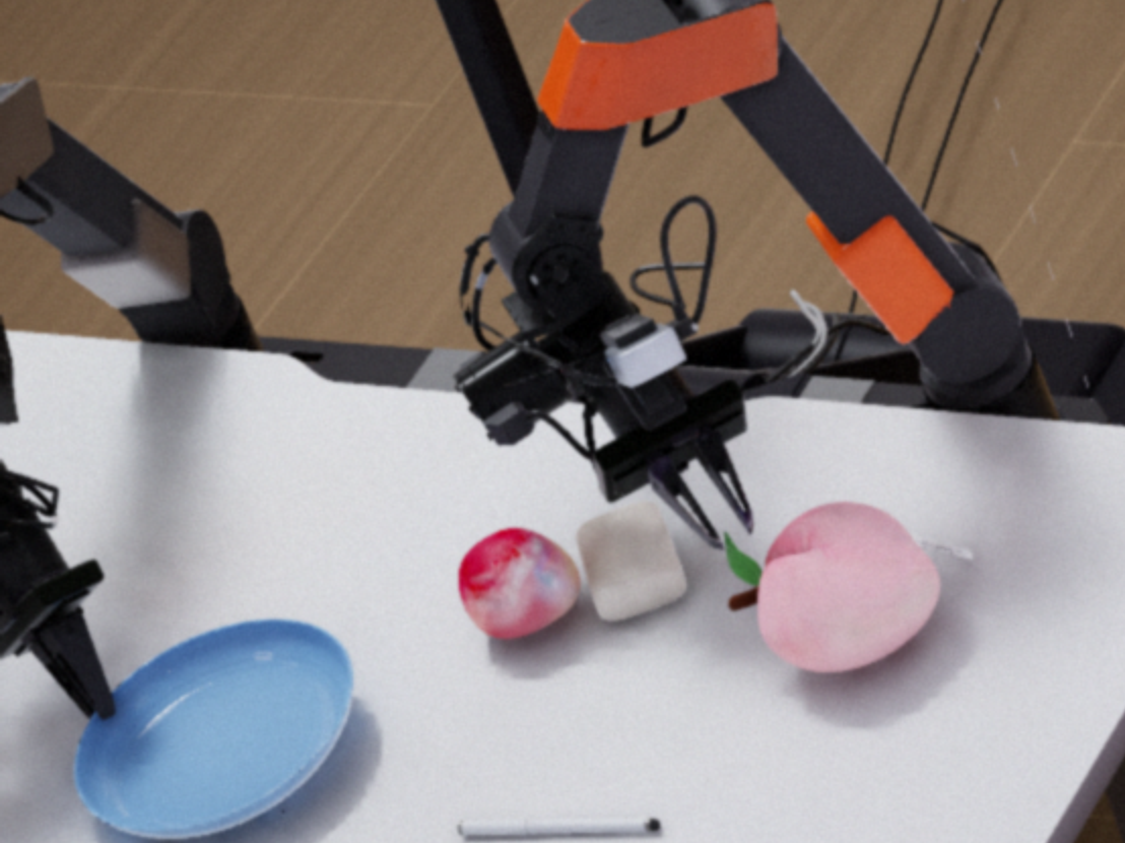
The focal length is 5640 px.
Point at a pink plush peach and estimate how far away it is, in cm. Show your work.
Position in the image: (866, 592)
Opposite edges: (828, 503), (873, 662)
Apparent span = sqrt((873 - 828)^2 + (662 - 503)^2) = 165 px
Real span ≈ 11.1 cm
Distance from the camera = focal length * real span / apparent span = 5640 * 11.1 / 165 = 379.4 cm
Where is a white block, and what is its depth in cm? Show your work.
Position in the image: (626, 555)
Opposite edges: (587, 575), (673, 546)
Apparent span = sqrt((673 - 587)^2 + (575 - 546)^2) = 91 px
Real span ≈ 6.0 cm
Distance from the camera = focal length * real span / apparent span = 5640 * 6.0 / 91 = 371.9 cm
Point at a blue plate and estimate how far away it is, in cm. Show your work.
Position in the image: (163, 768)
Opposite edges: (85, 805), (349, 654)
Apparent span = sqrt((349 - 85)^2 + (805 - 654)^2) = 304 px
Real span ≈ 19.8 cm
Distance from the camera = focal length * real span / apparent span = 5640 * 19.8 / 304 = 367.3 cm
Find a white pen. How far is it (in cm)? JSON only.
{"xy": [537, 825], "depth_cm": 357.3}
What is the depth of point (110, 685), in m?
3.835
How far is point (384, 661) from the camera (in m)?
3.768
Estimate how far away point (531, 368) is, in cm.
369.3
